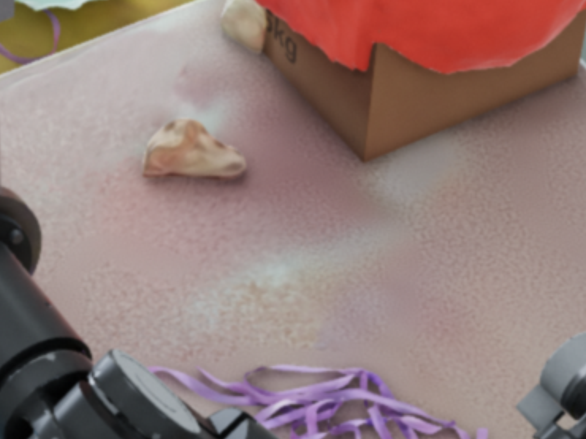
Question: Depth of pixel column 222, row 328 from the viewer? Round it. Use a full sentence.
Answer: The picture puts pixel column 222, row 328 at a depth of 2.6 m.

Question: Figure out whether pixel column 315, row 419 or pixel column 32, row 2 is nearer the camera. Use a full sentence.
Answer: Of pixel column 32, row 2 and pixel column 315, row 419, the lower depth value goes to pixel column 315, row 419.

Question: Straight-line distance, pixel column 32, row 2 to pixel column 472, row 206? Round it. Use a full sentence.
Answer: The straight-line distance between pixel column 32, row 2 and pixel column 472, row 206 is 0.6 m.

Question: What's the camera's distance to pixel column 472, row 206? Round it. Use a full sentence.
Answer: From the viewpoint of this photo, pixel column 472, row 206 is 2.8 m away.

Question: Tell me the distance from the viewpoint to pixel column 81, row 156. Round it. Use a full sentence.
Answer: In this image, the depth of pixel column 81, row 156 is roughly 2.8 m.

